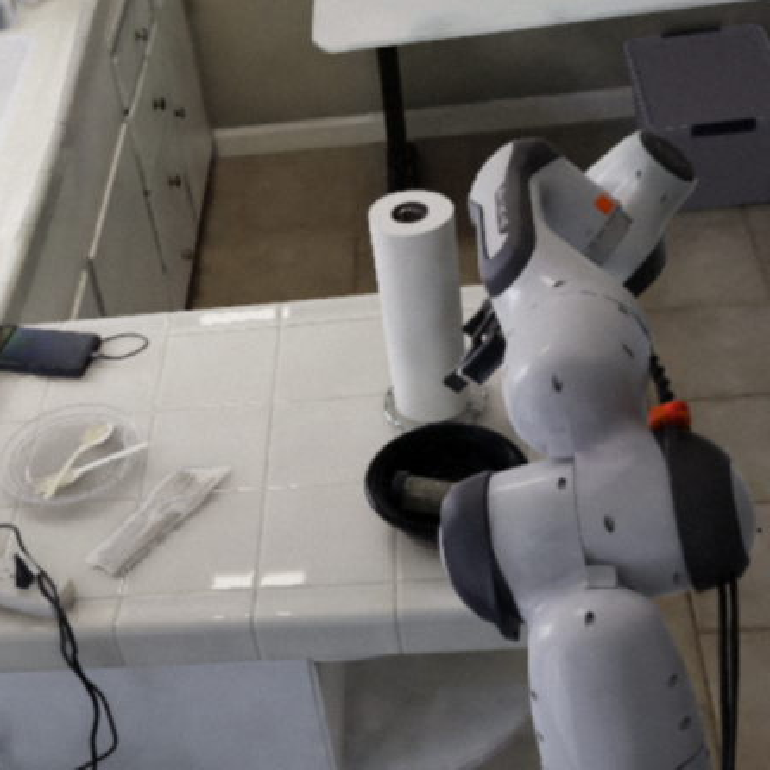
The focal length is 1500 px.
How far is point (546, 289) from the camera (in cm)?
116.0
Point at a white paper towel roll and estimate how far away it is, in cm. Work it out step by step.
Location: (420, 334)
Edge pixels: (381, 310), (460, 303)
Apparent size = √((460 - 381)² + (310 - 303)²) = 79 px
True size ≈ 9.0 cm
Distance = focal length × true size / apparent size = 1500 × 9.0 / 79 = 170.9 cm
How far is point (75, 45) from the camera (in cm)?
276.5
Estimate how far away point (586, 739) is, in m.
0.970
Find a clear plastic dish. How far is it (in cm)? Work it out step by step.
Location: (45, 453)
Edge pixels: (0, 454), (139, 454)
Apparent size = 139 - 0 = 139 px
True size ≈ 18.1 cm
Distance = focal length × true size / apparent size = 1500 × 18.1 / 139 = 195.3 cm
